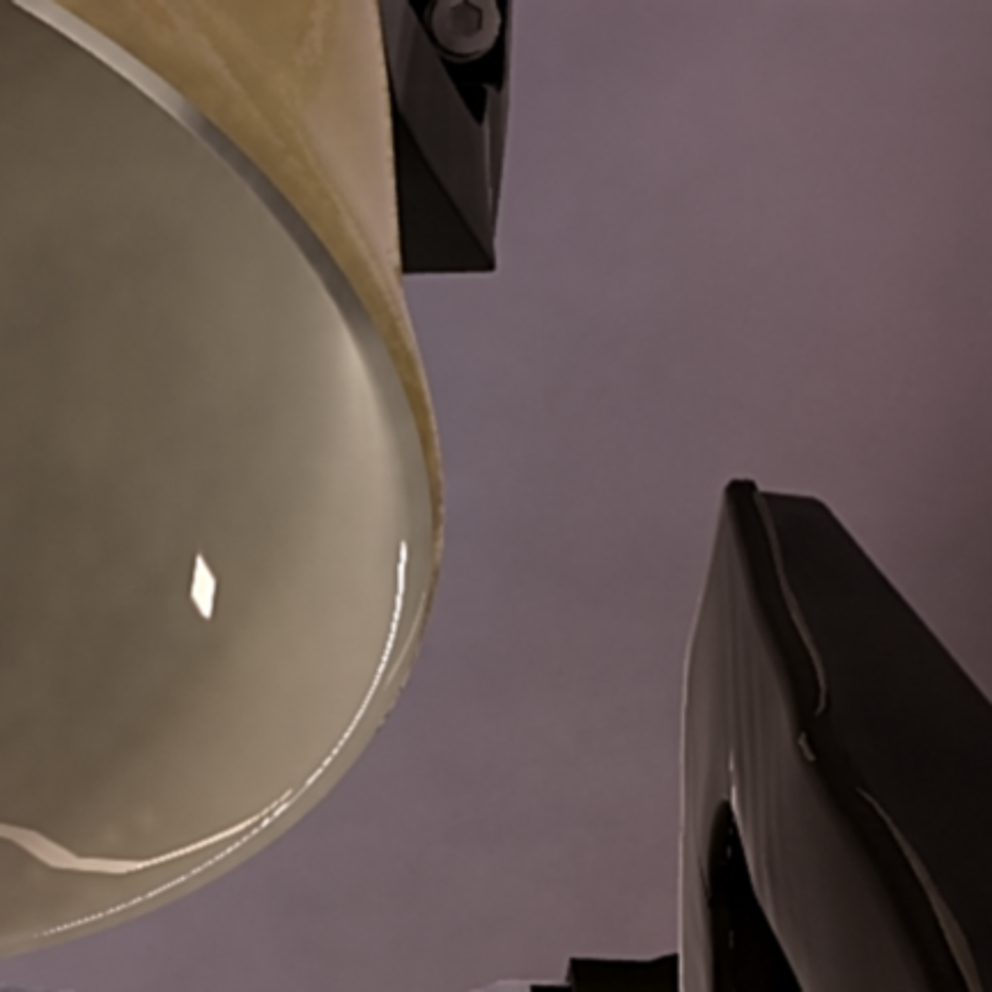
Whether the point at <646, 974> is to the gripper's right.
yes
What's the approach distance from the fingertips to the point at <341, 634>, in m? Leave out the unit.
0.008
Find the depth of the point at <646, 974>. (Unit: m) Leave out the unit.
0.514
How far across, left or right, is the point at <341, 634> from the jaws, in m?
0.008 to the right
